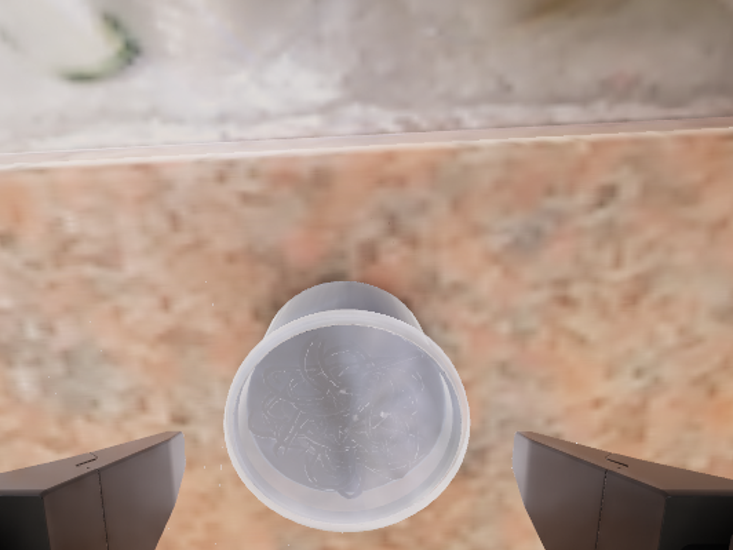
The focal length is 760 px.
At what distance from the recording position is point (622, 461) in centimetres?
15.0

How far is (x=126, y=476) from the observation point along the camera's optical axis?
150 millimetres

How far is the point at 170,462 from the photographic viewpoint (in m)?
0.176

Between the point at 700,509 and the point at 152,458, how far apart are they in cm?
11.0

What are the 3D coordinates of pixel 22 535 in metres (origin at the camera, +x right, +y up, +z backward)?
(-0.056, -0.043, -0.119)

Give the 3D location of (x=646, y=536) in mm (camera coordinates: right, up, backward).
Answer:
(47, -44, -127)

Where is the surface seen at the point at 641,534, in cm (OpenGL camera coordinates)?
(4.7, -4.5, -12.9)

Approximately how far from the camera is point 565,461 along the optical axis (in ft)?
0.521

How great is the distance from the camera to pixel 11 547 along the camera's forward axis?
12.0 cm

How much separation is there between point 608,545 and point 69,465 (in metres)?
0.103

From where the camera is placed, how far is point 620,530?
0.136m

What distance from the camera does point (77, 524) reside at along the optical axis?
0.426 feet

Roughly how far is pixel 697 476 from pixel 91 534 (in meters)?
0.110

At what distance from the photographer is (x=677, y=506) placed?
122 millimetres

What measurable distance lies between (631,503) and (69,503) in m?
0.098

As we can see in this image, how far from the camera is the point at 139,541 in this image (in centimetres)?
15.9
